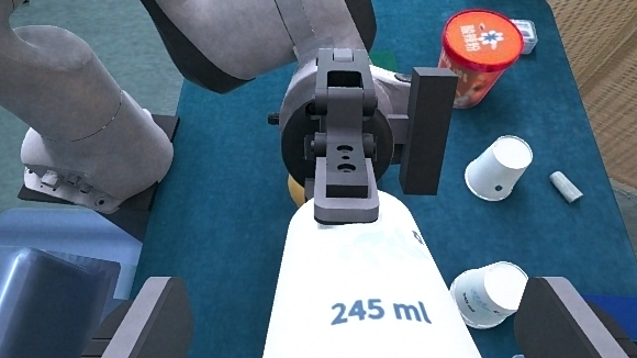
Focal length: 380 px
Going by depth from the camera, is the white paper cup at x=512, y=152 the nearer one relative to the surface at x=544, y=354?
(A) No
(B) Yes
(A)
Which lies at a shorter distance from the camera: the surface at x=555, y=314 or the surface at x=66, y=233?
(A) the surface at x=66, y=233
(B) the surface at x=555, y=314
(B)
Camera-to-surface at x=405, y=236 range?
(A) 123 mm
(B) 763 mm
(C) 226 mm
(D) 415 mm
(A)
